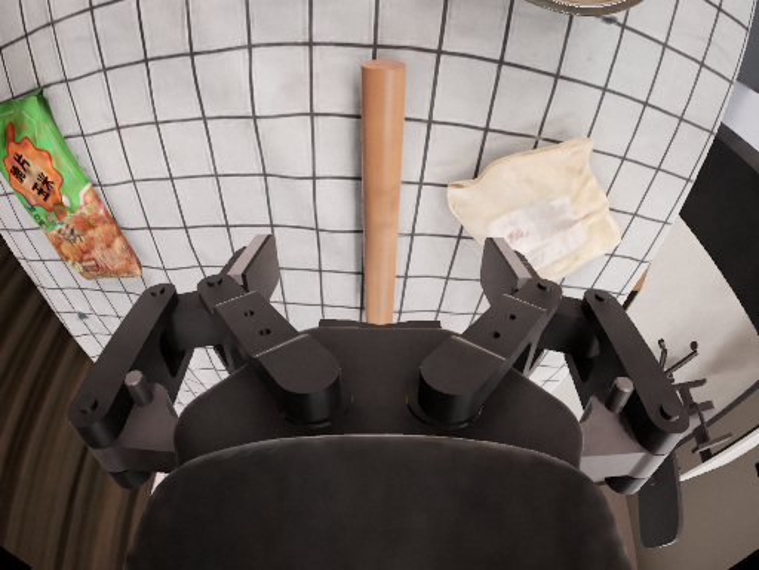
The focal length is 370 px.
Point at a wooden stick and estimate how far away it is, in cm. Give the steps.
Position in the image: (381, 226)
Endpoints: (361, 192), (399, 192)
Size in pixels = 399 - 361 = 38 px
Actual size ~ 2.5 cm
Distance from the camera = focal length * actual size / size in pixels = 370 * 2.5 / 38 = 24.3 cm
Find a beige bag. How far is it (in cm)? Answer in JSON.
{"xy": [503, 202], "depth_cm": 23.5}
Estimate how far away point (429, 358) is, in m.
0.068
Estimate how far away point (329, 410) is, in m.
0.064
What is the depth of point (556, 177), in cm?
21.9
